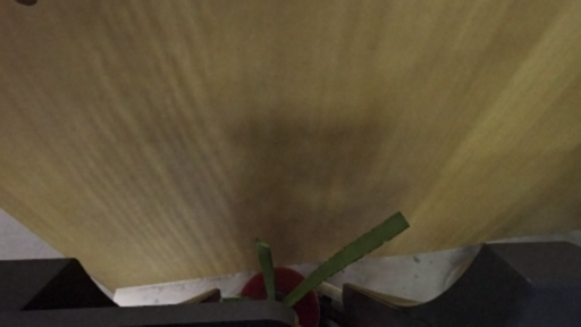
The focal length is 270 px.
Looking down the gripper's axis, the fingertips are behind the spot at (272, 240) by 2.3 centimeters.
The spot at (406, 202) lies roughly 8.7 centimeters from the fingertips.
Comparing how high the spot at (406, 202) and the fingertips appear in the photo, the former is higher.
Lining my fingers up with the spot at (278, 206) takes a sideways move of 0.1 centimeters to the left.
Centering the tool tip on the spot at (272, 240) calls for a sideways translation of 0.5 centimeters to the left.
